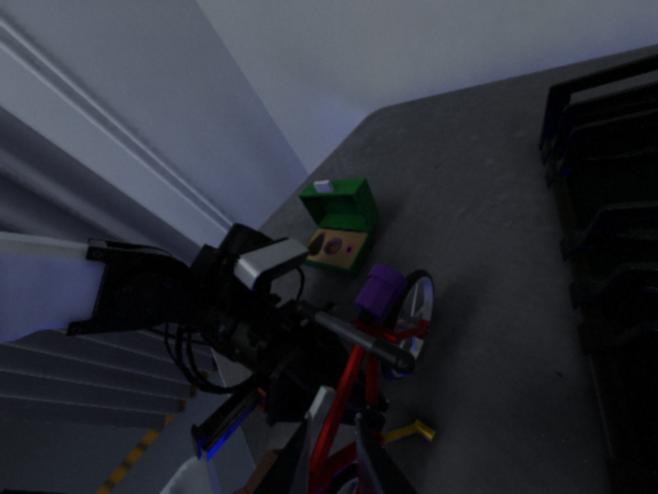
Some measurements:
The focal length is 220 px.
Question: farther from camera: the lamp at 382,302 or the case at 336,205?
Answer: the case

Question: Need depth of the bike at 330,402 from the camera.
Answer: 11.6 cm

Question: Farther one, pixel 300,440 or pixel 614,468?
Answer: pixel 614,468

Question: Camera-to-pixel 325,200 range?
Answer: 39.0 cm

Question: Length of the straight line joining pixel 360,351 and pixel 248,88?
Answer: 130.1 cm

Question: I want to know how far pixel 323,360 is from the camera.
Answer: 19.1 cm

Question: quick check: pixel 248,88 or pixel 360,351 closer to cam?
Answer: pixel 360,351

